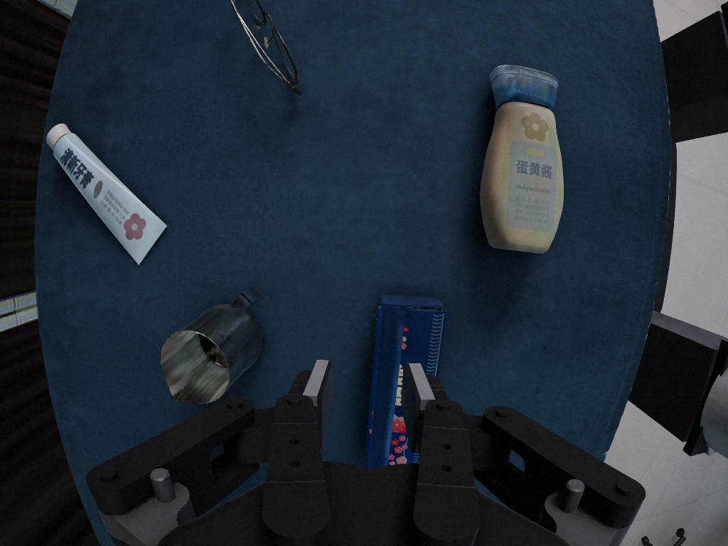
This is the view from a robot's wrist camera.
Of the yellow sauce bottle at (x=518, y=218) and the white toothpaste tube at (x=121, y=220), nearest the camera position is the yellow sauce bottle.
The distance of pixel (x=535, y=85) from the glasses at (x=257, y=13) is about 0.256 m.
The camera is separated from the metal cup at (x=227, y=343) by 0.259 m.
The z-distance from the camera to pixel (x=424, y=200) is 0.306 m.
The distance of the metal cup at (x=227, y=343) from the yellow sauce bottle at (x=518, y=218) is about 0.239 m.
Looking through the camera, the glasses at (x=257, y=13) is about 0.274 m away.
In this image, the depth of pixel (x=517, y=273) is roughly 0.313 m.
